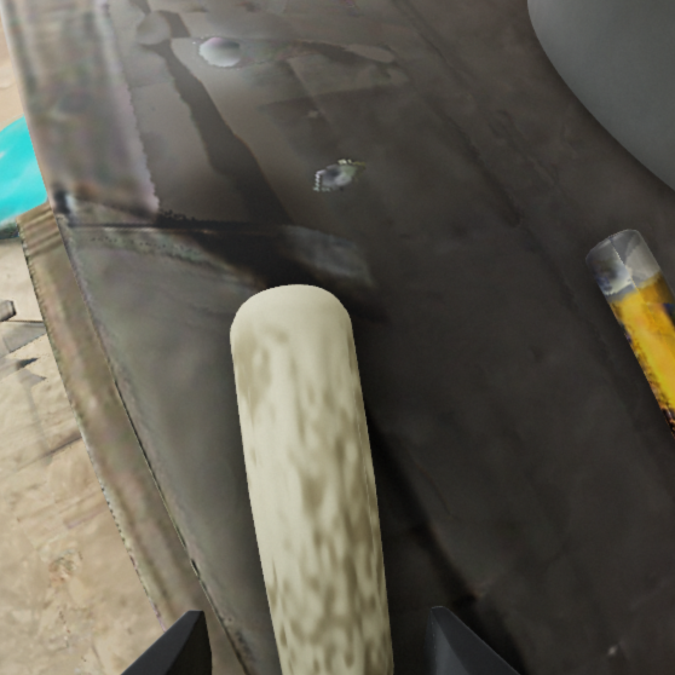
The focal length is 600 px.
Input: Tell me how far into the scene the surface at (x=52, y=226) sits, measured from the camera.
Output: About 16 cm
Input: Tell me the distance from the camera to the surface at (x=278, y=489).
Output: About 9 cm
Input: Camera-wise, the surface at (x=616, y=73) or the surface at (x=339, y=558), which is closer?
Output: The surface at (x=339, y=558)
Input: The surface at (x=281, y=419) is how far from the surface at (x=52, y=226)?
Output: About 11 cm
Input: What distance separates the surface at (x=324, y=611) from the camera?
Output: About 8 cm
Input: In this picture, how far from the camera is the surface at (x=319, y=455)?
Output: About 9 cm
